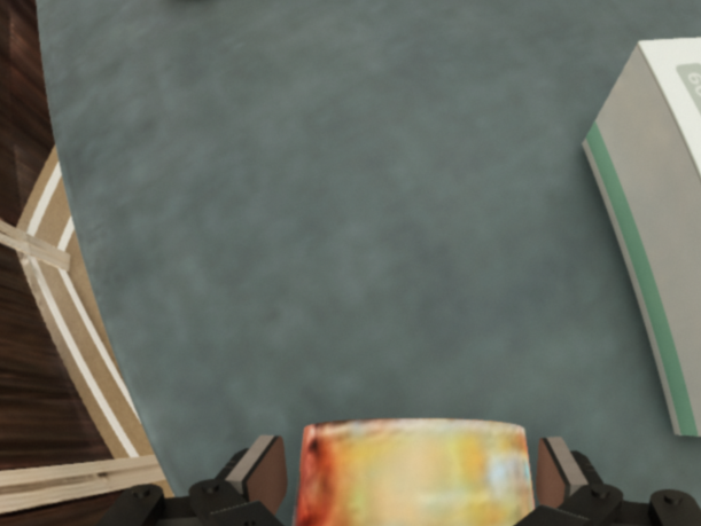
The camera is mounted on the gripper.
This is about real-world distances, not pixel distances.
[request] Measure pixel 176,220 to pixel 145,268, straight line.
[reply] About 3.1 centimeters.
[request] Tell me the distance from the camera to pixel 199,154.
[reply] About 29.3 centimeters.
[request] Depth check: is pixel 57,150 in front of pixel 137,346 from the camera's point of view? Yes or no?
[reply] No.
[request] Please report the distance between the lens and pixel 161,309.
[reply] About 27.0 centimeters.
